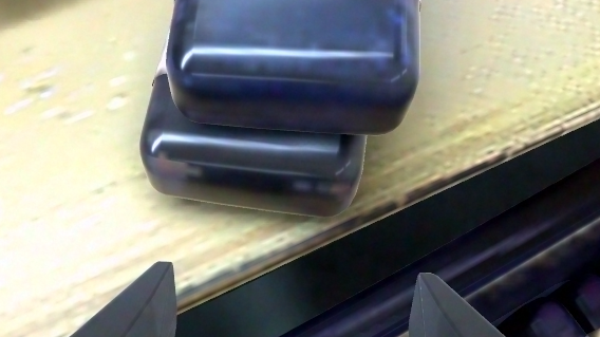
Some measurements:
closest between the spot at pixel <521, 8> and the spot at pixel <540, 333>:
The spot at pixel <521, 8>
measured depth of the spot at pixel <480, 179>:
1.046 m
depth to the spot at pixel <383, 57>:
0.139 m
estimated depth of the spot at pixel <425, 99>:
0.197 m
